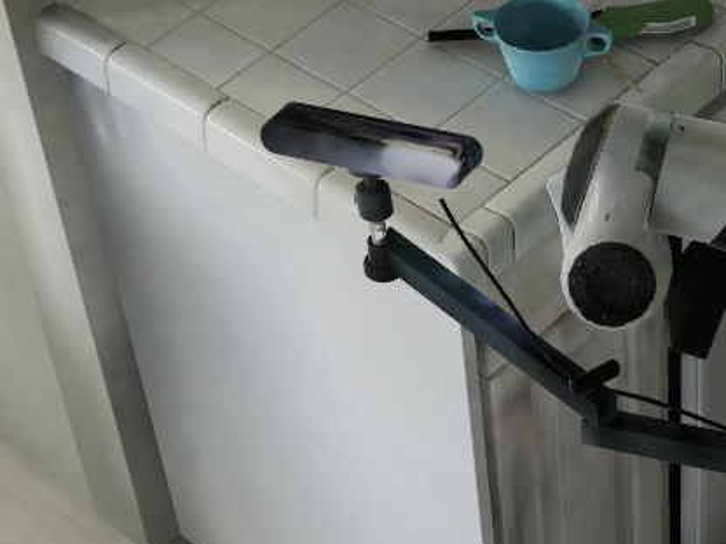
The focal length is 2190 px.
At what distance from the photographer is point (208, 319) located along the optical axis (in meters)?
2.546

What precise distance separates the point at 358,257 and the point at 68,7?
18.19 inches

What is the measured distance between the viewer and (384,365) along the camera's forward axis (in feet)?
7.489

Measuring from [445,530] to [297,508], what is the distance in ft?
1.044

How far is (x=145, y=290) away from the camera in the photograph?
2632 mm

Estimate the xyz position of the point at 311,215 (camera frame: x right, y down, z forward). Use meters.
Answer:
(-0.051, -0.056, 2.175)

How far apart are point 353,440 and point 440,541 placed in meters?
0.148

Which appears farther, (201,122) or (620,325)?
(201,122)

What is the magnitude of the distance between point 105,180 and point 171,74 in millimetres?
287

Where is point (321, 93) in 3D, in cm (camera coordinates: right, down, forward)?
(-4.2, -18.3, 223.9)

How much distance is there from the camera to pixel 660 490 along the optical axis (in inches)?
103.47

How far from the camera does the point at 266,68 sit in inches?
89.64

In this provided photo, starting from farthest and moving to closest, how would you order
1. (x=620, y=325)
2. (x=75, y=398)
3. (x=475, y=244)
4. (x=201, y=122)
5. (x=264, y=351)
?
(x=75, y=398), (x=264, y=351), (x=201, y=122), (x=475, y=244), (x=620, y=325)

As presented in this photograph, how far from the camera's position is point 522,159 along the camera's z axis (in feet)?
7.007

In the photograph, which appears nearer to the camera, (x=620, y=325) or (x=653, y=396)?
(x=620, y=325)

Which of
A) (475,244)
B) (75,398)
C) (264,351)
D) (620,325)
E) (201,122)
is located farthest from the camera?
(75,398)

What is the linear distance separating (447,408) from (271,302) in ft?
0.881

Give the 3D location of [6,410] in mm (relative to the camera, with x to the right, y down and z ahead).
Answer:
(-504, 196, 3096)

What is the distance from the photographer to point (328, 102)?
222.8 cm

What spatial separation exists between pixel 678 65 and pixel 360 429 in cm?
53.9

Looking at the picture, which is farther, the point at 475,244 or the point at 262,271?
the point at 262,271

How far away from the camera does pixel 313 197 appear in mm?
2157

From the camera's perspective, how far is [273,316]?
2.413 metres
